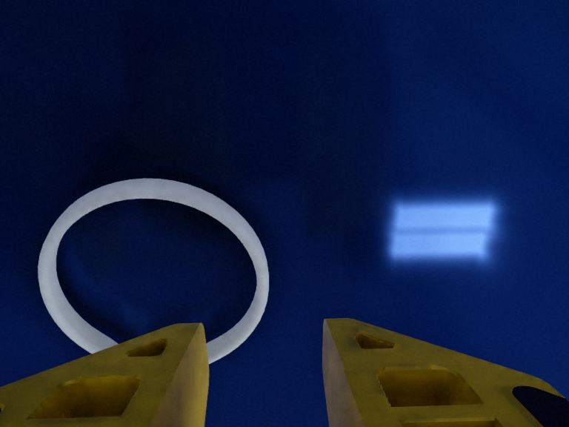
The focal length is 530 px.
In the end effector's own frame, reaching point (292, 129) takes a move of 0.2 inches to the right, 1.3 inches up and 0.8 inches forward.
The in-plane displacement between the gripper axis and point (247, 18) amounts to 0.1 inches to the left and 2.1 inches up.
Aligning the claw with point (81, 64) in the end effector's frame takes 1.2 inches to the left and 1.8 inches up.
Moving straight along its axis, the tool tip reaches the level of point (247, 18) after 0.8 inches.
